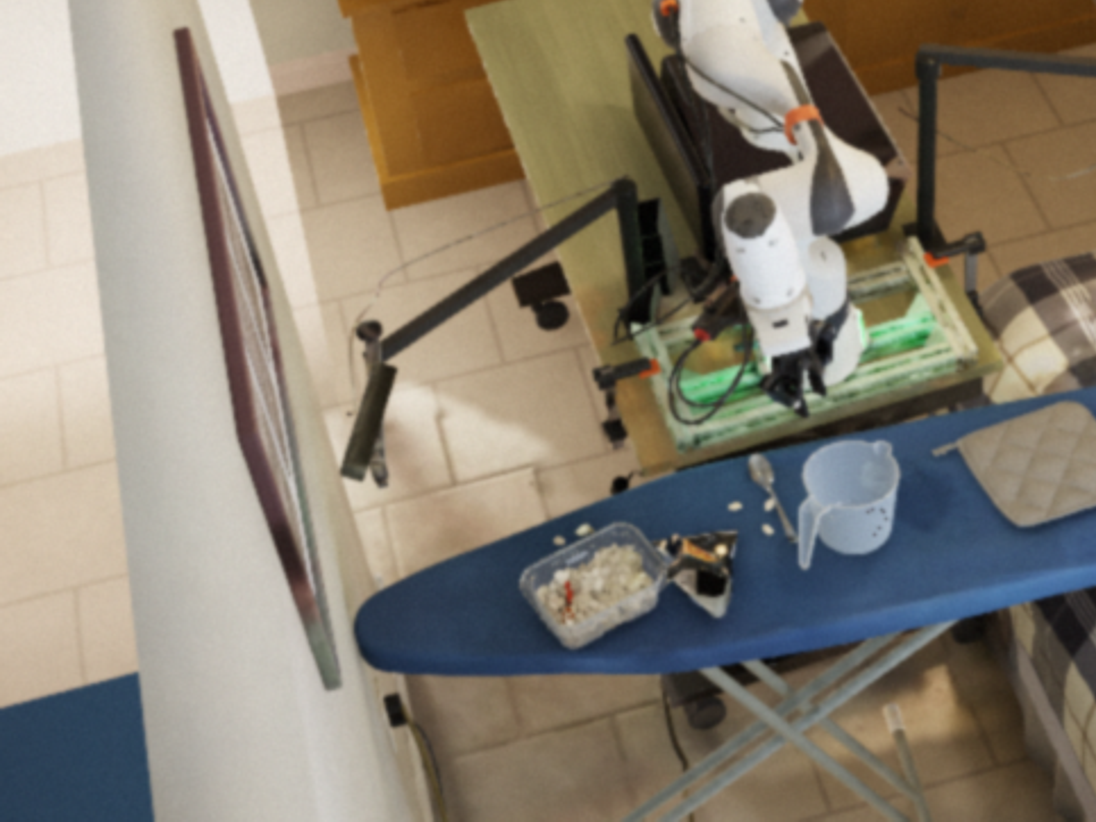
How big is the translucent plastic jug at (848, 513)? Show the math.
True span ≈ 16.0 cm
Edge pixels: (848, 440), (848, 553)
Span in the image = 553 - 440 = 113 px
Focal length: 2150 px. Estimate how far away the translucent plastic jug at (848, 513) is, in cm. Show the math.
Depth = focal length * true span / span in the image = 2150 * 16.0 / 113 = 304.4 cm
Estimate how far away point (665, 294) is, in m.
3.55
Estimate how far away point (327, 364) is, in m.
4.62
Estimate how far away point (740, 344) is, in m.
3.38
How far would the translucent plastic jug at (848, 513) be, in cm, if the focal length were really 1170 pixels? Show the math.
Depth = focal length * true span / span in the image = 1170 * 16.0 / 113 = 165.7 cm
